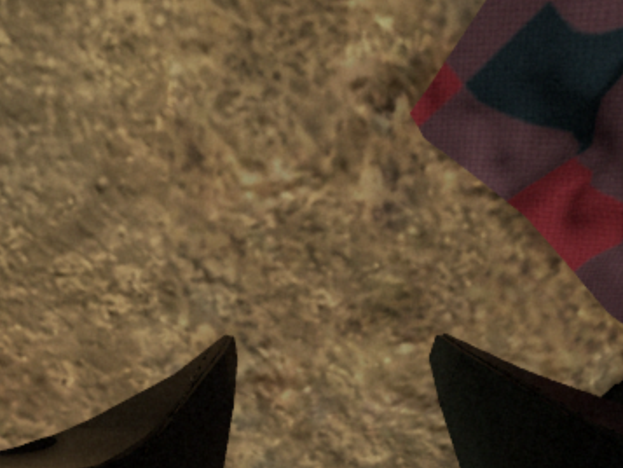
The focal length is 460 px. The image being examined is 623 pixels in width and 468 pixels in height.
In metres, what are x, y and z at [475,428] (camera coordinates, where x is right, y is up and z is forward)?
(0.036, -0.042, 0.105)

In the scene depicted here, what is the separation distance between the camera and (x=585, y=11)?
0.233 meters

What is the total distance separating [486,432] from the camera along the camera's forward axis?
0.327 feet

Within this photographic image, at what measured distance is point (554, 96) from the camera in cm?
24.4

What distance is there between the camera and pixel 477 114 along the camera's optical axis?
249 mm

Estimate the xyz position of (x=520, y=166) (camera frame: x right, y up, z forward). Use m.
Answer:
(0.113, 0.038, 0.254)

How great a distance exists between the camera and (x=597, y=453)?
0.216 feet

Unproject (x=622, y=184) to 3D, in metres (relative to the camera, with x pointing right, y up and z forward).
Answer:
(0.173, 0.029, 0.264)

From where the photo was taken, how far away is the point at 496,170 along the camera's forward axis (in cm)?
25.5

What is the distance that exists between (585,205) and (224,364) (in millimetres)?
244

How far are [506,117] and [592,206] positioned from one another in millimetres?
77

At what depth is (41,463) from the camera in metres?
0.048

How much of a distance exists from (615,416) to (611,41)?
226 millimetres

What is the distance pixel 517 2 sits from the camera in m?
0.234

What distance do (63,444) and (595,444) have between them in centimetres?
7.0

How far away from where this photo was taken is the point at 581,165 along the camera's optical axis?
25.5 cm
